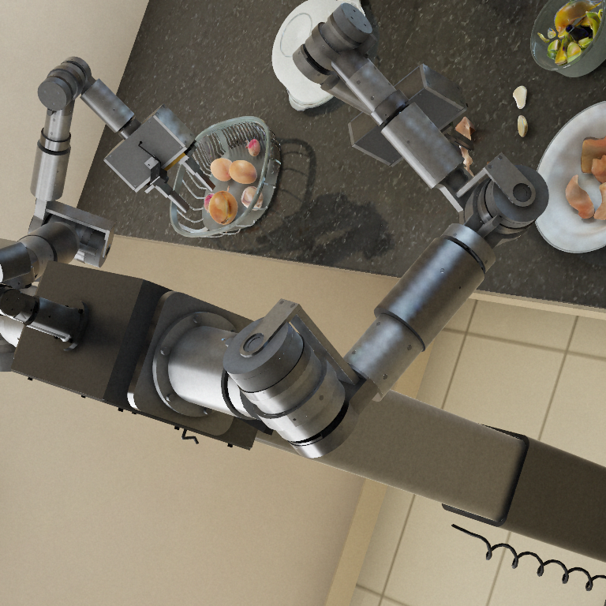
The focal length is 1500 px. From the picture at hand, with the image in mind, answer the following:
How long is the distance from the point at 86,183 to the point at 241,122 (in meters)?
0.599

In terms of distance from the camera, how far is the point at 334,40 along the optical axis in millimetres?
1976

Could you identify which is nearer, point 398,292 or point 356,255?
point 398,292

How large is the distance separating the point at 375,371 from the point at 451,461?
630 millimetres

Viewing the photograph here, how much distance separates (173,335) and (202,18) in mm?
1279

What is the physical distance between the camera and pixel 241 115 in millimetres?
2833

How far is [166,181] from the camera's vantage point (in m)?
2.640

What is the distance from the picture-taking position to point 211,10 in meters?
3.043

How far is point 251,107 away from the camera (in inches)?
110.90

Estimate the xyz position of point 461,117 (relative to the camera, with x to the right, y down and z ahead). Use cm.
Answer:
(24.7, -29.1, 235.1)

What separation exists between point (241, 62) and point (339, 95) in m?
0.879

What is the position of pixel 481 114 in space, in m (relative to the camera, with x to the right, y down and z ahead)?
(0.275, -0.290, 2.316)

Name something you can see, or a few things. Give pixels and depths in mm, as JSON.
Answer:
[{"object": "onion skin", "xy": [585, 210], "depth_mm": 2068}, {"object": "unpeeled golden onion", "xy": [224, 201], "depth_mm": 2699}]

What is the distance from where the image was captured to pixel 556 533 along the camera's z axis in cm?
257.6

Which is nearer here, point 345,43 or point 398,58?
point 345,43

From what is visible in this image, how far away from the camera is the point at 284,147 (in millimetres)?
2693

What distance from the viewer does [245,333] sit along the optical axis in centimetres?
179.9

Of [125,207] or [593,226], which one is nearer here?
[593,226]
